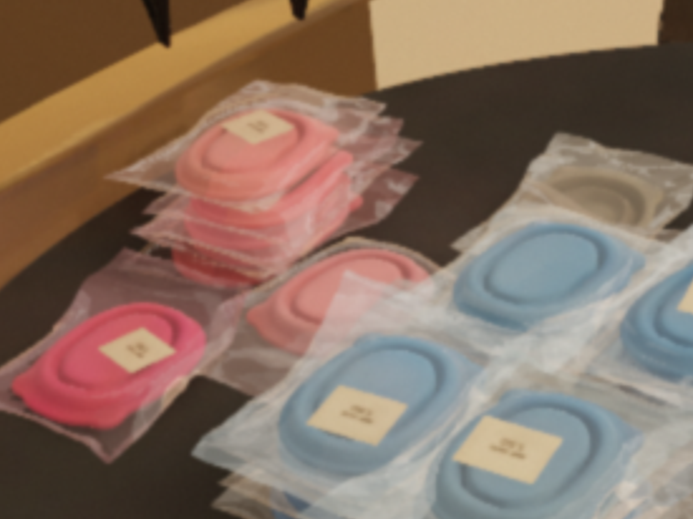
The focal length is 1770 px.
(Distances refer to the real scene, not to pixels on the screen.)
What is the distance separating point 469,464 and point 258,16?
674 millimetres

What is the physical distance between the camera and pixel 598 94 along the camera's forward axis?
151.7 centimetres

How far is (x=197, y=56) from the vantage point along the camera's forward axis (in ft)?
4.794

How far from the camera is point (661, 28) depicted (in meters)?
1.717

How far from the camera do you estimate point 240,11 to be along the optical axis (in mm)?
1573

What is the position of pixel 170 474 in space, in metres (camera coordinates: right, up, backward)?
(-0.108, -0.132, -1.080)

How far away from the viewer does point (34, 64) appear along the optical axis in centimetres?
216.4

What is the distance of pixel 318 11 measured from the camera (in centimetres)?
151.5

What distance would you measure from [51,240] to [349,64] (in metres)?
0.396

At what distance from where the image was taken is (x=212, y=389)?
115.6 centimetres

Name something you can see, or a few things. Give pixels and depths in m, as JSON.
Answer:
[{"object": "bagged hot pink container", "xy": [97, 374], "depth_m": 1.146}, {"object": "stacked blue container", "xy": [538, 285], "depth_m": 1.124}, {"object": "stacked pink container", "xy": [233, 154], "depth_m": 1.279}]

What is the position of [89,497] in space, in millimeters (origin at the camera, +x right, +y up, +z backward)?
(-155, -144, -1062)

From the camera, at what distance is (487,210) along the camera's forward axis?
1.351 metres
